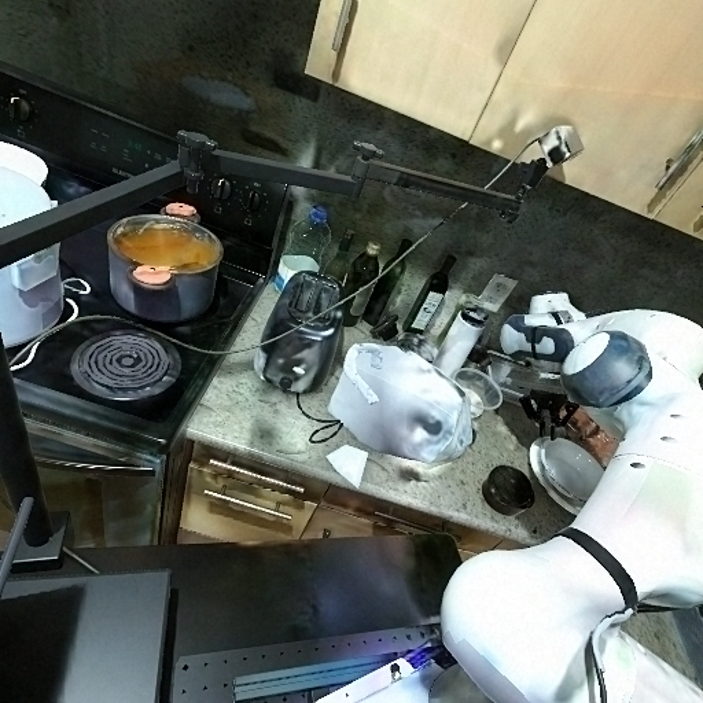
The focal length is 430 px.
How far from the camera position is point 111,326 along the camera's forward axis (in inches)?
35.33

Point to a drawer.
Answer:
(216, 500)

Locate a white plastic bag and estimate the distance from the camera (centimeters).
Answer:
[405,419], 88.6 centimeters

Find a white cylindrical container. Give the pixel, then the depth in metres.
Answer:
(462, 331), 1.073 metres

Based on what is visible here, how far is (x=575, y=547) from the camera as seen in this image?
0.375 metres

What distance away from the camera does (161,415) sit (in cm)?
78.2

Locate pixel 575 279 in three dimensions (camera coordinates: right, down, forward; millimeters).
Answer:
(613, -197, 1183)

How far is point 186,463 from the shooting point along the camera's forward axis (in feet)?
3.241

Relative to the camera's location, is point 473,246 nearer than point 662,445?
No

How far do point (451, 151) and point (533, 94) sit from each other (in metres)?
0.358

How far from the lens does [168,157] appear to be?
1009 millimetres

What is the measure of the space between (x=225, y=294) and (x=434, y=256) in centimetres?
57.0

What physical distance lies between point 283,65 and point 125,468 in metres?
0.907

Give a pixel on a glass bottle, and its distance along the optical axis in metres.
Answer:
(418, 324), 1.265 metres

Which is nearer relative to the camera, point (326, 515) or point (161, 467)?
point (161, 467)

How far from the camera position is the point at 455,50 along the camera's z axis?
66.1cm

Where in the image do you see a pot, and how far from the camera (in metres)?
[176,297], 0.895 metres

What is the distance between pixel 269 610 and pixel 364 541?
0.661ft

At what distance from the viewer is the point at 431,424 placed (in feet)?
2.814

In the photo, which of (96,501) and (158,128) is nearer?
(96,501)

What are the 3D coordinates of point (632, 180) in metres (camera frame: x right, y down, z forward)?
(0.481, -0.293, 0.741)

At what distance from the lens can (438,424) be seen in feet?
2.791
